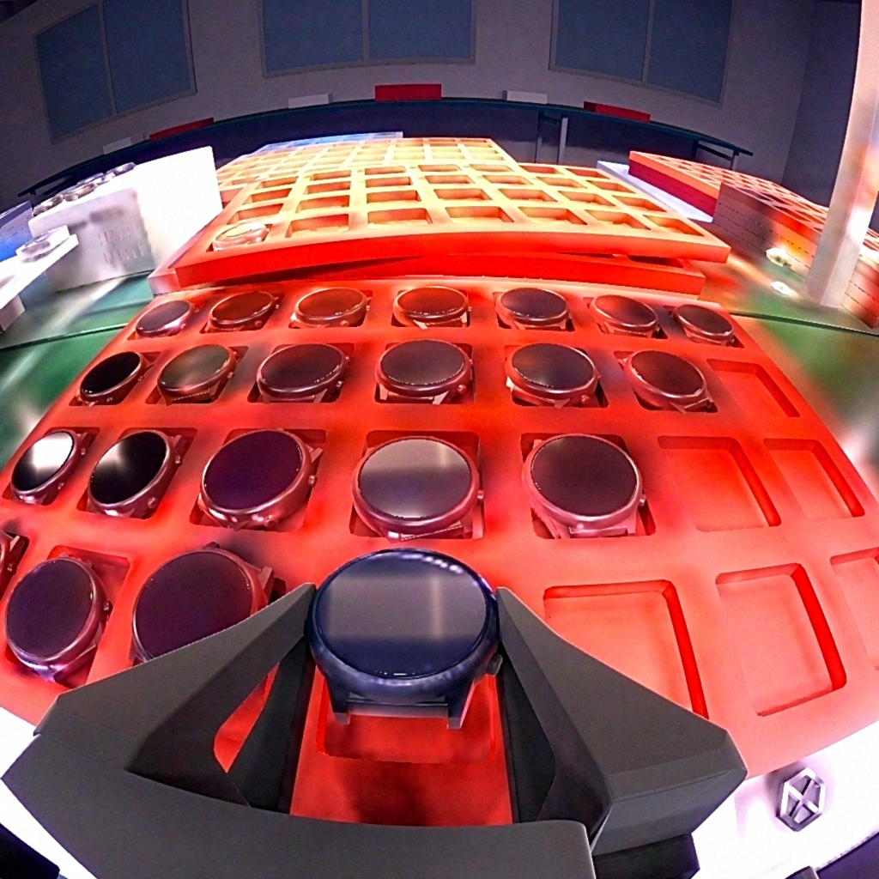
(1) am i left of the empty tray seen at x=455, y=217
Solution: Yes.
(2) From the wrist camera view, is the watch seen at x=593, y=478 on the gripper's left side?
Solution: No.
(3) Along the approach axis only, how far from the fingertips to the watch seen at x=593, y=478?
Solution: About 6.4 centimeters.
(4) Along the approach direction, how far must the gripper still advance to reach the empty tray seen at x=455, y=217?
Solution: About 32.5 centimeters.
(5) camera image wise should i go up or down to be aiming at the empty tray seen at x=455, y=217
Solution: Up.
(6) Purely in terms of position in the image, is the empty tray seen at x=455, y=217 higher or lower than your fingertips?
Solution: Higher.
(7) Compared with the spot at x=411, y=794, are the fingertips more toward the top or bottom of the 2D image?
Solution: Top.
